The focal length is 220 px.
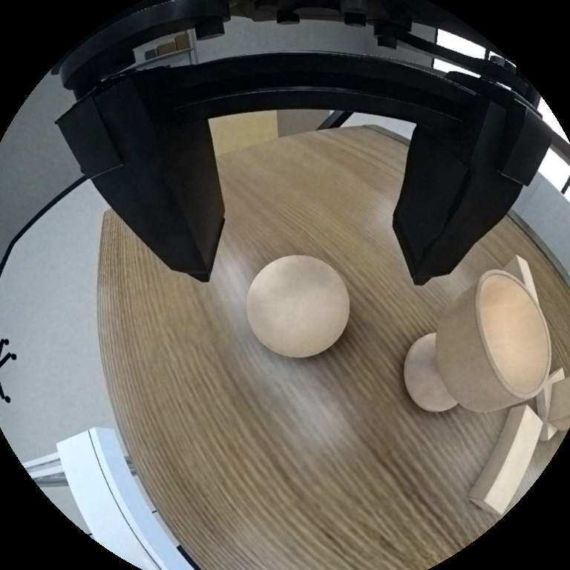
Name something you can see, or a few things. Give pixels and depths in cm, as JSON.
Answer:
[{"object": "wooden ball", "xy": [312, 311], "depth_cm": 6.9}, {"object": "wooden goblet", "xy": [504, 364], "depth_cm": 5.5}]

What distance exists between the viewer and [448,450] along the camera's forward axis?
0.06 m

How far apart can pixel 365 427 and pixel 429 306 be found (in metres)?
0.08

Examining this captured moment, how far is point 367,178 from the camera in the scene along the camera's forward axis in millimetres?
184

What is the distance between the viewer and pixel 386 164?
205 millimetres

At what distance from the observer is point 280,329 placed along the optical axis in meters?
0.07

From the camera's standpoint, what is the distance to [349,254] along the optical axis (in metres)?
0.13

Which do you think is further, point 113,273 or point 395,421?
point 113,273

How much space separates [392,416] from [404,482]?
3.6 centimetres

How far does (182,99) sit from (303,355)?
0.08 meters

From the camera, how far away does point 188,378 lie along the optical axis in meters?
0.09

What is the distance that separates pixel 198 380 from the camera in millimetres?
93

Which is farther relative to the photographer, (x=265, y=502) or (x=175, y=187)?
(x=265, y=502)

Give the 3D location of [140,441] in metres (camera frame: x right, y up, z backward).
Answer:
(-0.072, -0.078, -0.073)

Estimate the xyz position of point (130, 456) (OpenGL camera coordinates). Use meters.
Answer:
(-0.079, -0.088, -0.067)

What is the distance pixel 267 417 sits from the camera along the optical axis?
0.08 meters

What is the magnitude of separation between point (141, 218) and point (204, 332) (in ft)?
0.27

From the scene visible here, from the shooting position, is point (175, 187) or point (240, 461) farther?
point (240, 461)
